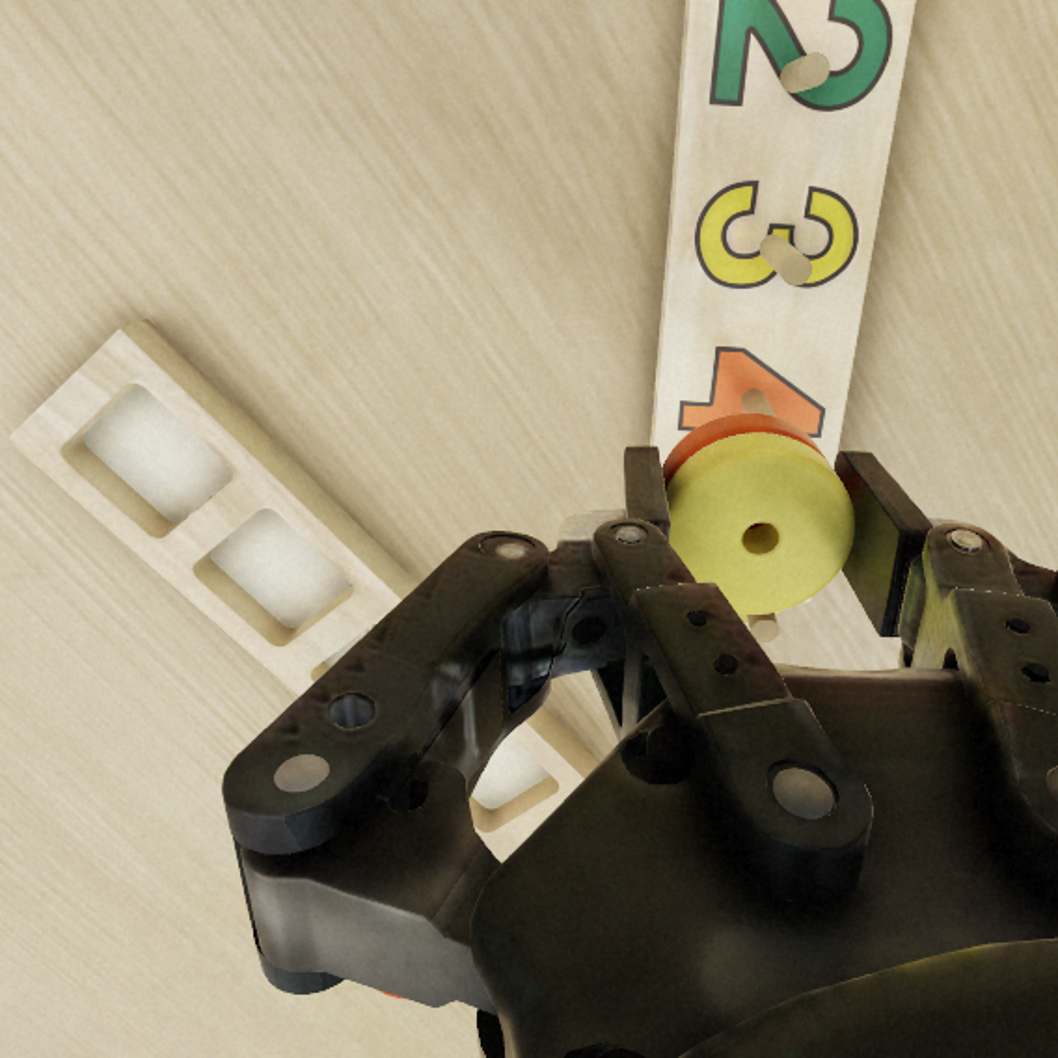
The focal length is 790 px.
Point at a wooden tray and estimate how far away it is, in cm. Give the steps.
Pixel: (233, 544)
Edge pixels: (155, 569), (277, 445)
Size in the image = sqrt((277 - 155)^2 + (569 - 445)^2) = 174 px
True size: about 5.6 cm
Distance = focal length * true size / size in the image = 790 * 5.6 / 174 = 25.4 cm
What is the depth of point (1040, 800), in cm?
7.0
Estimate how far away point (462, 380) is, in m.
0.236
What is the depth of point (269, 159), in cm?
21.5
